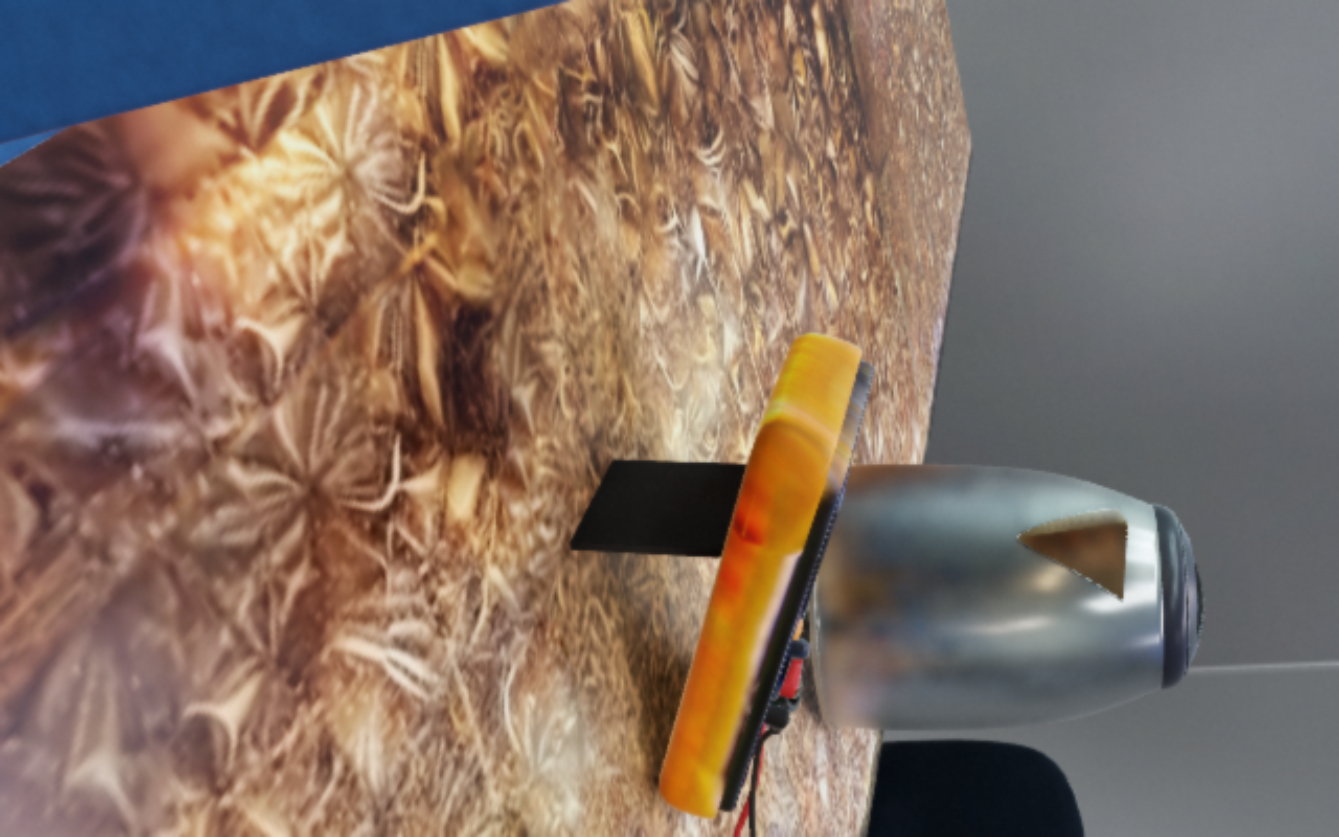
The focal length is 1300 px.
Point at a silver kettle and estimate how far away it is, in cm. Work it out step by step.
Position in the image: (1109, 578)
Endpoints: (1007, 467), (1007, 727)
Size in the image = 727 - 467 = 260 px
True size ≈ 14.0 cm
Distance = focal length · true size / size in the image = 1300 · 14.0 / 260 = 70.0 cm
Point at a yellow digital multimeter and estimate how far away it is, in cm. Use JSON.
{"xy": [729, 685], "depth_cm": 46.1}
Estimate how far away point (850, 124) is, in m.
1.021
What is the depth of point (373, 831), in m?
0.341
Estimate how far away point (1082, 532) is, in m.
0.656
